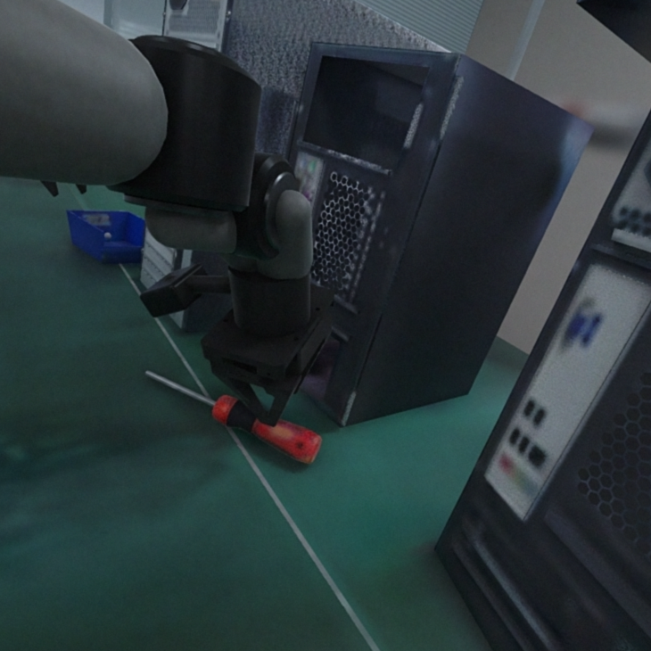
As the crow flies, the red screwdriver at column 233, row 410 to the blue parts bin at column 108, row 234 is 52cm.
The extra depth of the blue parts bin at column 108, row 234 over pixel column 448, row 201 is 36cm.
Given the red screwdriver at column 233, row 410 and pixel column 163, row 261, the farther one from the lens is pixel column 163, row 261.
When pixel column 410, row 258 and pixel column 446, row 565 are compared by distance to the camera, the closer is pixel column 446, row 565.
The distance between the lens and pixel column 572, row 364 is 26cm.
